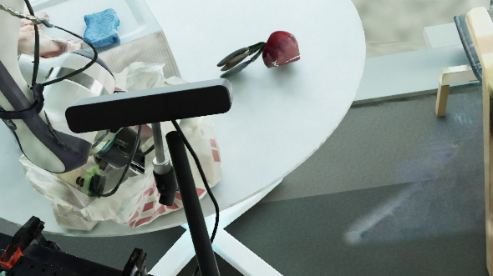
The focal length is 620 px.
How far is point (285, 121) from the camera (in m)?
1.258
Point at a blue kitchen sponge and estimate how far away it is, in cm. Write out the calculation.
Position in the image: (100, 22)
Endpoints: (84, 33), (119, 24)
Size in the image = √((119 − 84)² + (33 − 24)²) = 36 px
Physical size ≈ 7.2 cm
Distance from the camera = focal length × physical size / size in the image = 620 × 7.2 / 36 = 124.0 cm
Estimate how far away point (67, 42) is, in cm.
120.5
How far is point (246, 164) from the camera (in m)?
1.202
